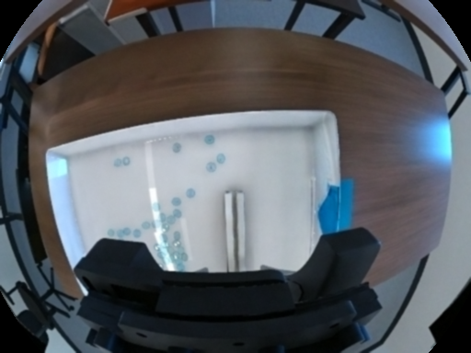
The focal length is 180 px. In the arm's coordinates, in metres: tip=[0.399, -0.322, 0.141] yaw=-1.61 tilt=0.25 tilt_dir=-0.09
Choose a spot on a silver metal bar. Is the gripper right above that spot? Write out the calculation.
Silver metal bar: pixel (235, 201)
Going straight down, the gripper lands at: (232, 247)
Offset right in the image ≈ 0.006 m
Offset up in the image ≈ 0.052 m
Image right, in the arm's axes = (cos(yaw), sin(yaw)) = (cos(-1.61), sin(-1.61)) = (-0.039, -0.999)
Image up, in the arm's axes = (-sin(yaw), cos(yaw)) = (0.999, -0.039)
Move = offset right × image right + offset up × image up = 0.006 × (-0.039, -0.999) + 0.052 × (0.999, -0.039) = (0.052, -0.008) m
New position = tip + move = (0.399, -0.322) + (0.052, -0.008) = (0.451, -0.330) m
Length of the move = √(0.052² + (-0.008)²) = 0.053 m
Lined up (within 0.02 m)? 0.053 ≥ 0.02, so no
